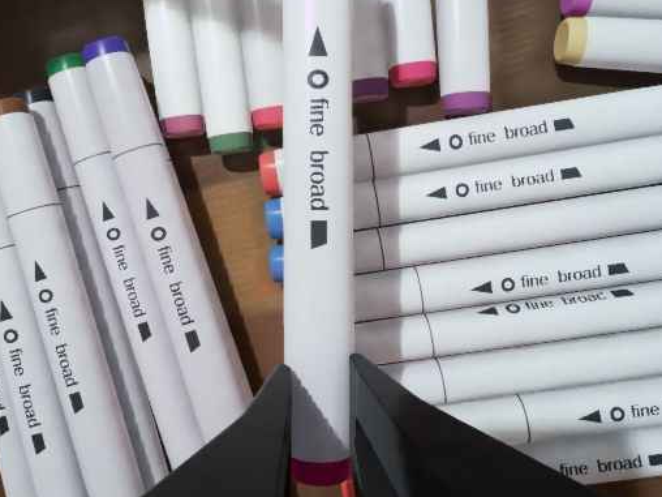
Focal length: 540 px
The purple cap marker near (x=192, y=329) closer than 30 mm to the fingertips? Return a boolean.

False

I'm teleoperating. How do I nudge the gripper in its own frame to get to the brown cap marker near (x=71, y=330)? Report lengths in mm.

Left 73 mm / down 11 mm / forward 39 mm

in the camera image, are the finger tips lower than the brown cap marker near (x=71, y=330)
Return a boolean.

True

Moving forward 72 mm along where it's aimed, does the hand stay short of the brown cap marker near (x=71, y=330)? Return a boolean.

False

